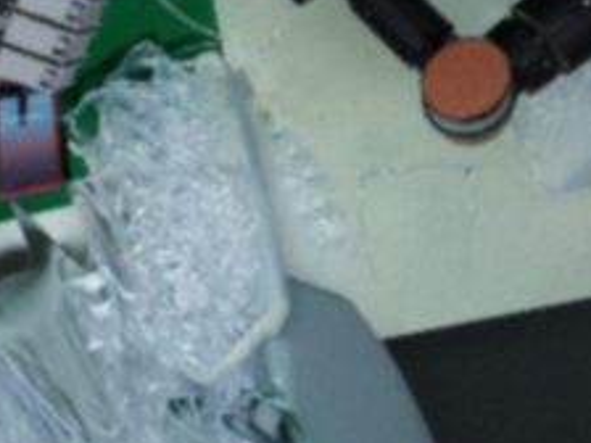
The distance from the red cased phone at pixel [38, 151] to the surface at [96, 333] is 24.3 centimeters.
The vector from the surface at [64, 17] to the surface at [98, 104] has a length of 22.1 centimeters.
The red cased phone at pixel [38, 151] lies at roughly 75.2 centimeters from the camera.
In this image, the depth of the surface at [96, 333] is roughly 83.2 centimeters.
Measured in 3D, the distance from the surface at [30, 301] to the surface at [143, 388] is 19.5 centimeters.
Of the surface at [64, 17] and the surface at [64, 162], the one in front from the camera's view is the surface at [64, 17].
